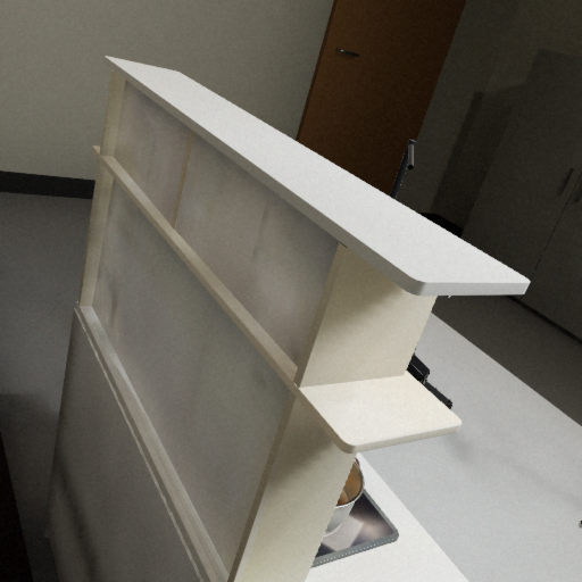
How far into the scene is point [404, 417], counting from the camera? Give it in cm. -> 47.5 centimetres
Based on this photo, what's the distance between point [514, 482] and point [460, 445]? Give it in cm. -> 11.5 centimetres
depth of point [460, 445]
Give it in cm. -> 115.7 centimetres
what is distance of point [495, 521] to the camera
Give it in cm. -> 98.3 centimetres
